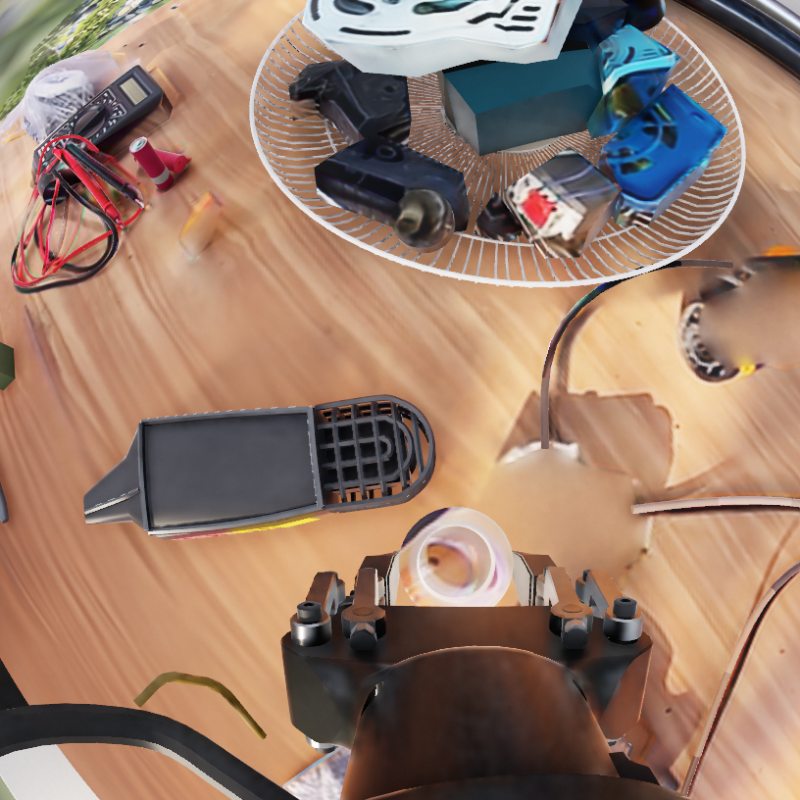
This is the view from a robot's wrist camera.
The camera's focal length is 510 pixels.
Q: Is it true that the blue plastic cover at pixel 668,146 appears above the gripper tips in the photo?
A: Yes.
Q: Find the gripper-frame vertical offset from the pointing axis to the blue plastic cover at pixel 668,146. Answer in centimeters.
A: The up/down offset of the blue plastic cover at pixel 668,146 from the tool axis, in the tool frame, is 24.6 cm up.
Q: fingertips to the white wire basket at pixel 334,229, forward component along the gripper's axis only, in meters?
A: That'd be 0.037 m.
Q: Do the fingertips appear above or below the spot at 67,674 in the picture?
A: In the picture, the fingertips are above the spot at 67,674.
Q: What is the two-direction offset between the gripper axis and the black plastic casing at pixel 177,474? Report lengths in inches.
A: The in-plane displacement from the gripper axis to the black plastic casing at pixel 177,474 amounts to 5.6 in to the left and 1.5 in up.
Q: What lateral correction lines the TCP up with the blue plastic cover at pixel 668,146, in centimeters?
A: Roughly 14.1 cm to the right for the blue plastic cover at pixel 668,146.
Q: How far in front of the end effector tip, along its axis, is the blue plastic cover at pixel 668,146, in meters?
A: Still 0.061 m.
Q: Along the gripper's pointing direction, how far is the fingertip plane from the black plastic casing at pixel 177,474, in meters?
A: Looks like 0.012 m.
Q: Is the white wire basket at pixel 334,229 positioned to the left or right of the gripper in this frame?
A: For the white wire basket at pixel 334,229, it's left.
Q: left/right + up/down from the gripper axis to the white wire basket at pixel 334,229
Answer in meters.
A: To center the white wire basket at pixel 334,229 on the tool axis, the gripper moves 0.063 m to the left and 0.166 m up.
